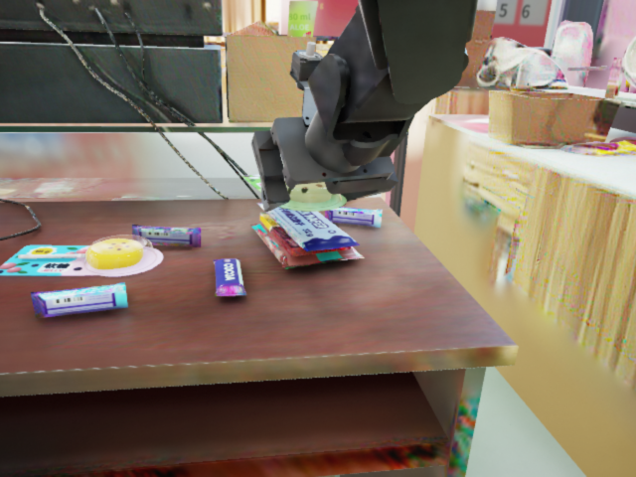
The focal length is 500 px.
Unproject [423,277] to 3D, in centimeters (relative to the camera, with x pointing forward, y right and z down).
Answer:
(51.3, 10.8, 4.0)

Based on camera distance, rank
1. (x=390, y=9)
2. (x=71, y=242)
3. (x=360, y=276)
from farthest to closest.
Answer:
(x=71, y=242)
(x=360, y=276)
(x=390, y=9)

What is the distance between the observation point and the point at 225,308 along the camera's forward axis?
440 mm

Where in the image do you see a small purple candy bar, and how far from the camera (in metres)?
(232,272), 0.478 metres

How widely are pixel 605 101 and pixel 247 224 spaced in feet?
4.00

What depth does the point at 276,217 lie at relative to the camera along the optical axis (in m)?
0.57

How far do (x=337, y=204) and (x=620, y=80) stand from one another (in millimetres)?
1362

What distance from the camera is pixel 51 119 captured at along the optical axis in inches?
26.07

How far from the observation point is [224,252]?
21.78 inches

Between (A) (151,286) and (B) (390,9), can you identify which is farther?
(A) (151,286)

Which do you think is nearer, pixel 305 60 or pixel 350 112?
pixel 350 112

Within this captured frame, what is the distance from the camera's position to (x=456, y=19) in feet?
0.82

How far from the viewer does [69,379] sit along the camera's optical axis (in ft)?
1.16

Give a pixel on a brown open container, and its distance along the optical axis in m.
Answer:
[564, 111], 1.399 m

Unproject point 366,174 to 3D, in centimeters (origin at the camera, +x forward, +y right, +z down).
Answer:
(44.1, 4.2, -5.6)

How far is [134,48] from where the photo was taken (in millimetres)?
650

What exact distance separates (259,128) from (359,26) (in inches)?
14.92

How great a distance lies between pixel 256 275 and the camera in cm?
50.3

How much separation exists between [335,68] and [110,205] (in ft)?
1.52
